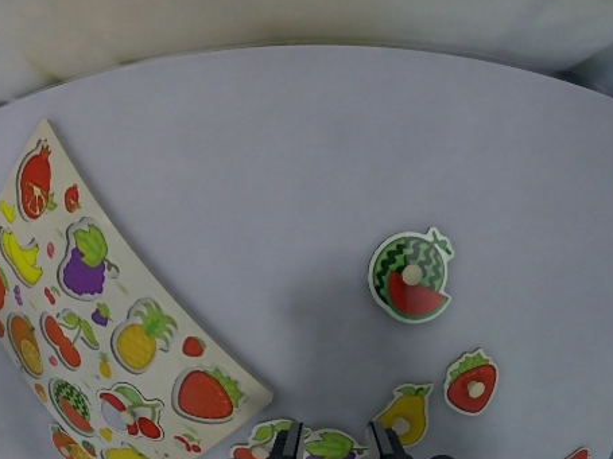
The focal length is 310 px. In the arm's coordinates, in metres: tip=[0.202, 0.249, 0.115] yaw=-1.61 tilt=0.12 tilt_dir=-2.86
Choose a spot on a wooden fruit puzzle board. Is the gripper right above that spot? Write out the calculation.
Wooden fruit puzzle board: at (82, 310)
Where the gripper would land: (332, 397)
Offset right in the picture ≈ -0.191 m
Offset up in the picture ≈ 0.056 m
Picture right, in the arm's axes = (cos(yaw), sin(yaw)) = (cos(-1.61), sin(-1.61)) = (-0.039, -0.999)
Picture up, in the arm's axes = (-sin(yaw), cos(yaw)) = (0.999, -0.039)
Move = offset right × picture right + offset up × picture up = -0.191 × (-0.039, -0.999) + 0.056 × (0.999, -0.039) = (0.063, 0.189) m
New position = tip + move = (0.202, 0.249) + (0.063, 0.189) = (0.265, 0.438) m
Distance to move = √(0.063² + 0.189²) = 0.199 m
Lined up (within 0.02 m)? 0.199 ≥ 0.02, so no
